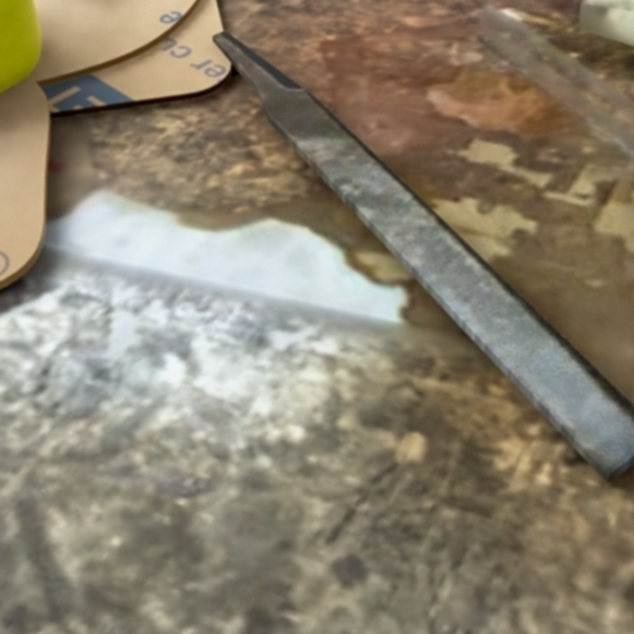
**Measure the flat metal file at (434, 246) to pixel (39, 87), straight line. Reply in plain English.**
In the real scene, the flat metal file at (434, 246) and pixel (39, 87) are separated by 170 millimeters, point to point.

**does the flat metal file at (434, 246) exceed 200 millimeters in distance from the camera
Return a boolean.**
true

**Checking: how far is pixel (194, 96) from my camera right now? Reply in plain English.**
Seen from the camera, pixel (194, 96) lies at a depth of 445 millimeters.

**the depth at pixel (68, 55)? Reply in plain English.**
The range from the camera to pixel (68, 55) is 460 millimeters.

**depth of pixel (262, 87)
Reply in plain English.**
Looking through the camera, pixel (262, 87) is about 437 millimeters away.

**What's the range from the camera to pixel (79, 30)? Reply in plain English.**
In this image, the depth of pixel (79, 30) is roughly 473 millimeters.

